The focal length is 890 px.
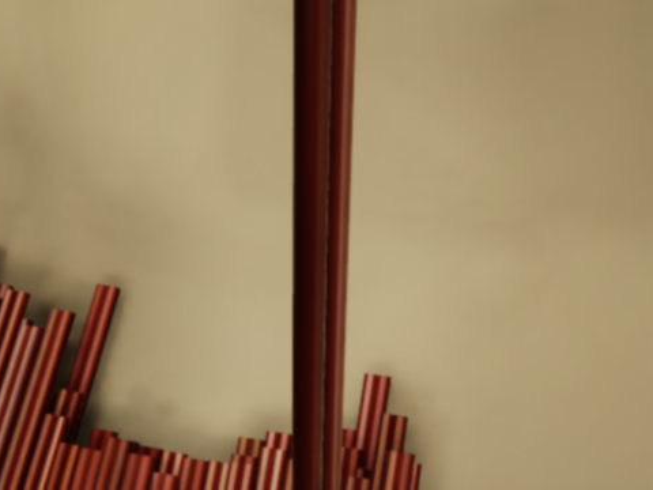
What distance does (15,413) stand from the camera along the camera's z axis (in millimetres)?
199

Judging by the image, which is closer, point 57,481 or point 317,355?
point 317,355

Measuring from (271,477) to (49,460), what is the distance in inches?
1.92

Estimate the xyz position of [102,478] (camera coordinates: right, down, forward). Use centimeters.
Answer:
(-4.7, 4.9, 18.8)

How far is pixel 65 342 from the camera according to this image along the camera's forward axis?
203mm

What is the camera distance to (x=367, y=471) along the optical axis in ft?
0.61

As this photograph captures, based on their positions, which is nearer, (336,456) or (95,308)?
(336,456)

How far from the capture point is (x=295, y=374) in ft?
0.26

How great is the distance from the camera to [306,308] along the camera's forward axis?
76 millimetres

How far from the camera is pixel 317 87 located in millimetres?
68

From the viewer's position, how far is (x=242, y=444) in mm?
191

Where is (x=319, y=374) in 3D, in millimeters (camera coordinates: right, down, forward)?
(-1, 12, 80)

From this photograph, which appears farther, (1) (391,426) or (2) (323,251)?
(1) (391,426)

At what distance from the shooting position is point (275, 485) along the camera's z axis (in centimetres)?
18.5

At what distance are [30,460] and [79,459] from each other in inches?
0.46
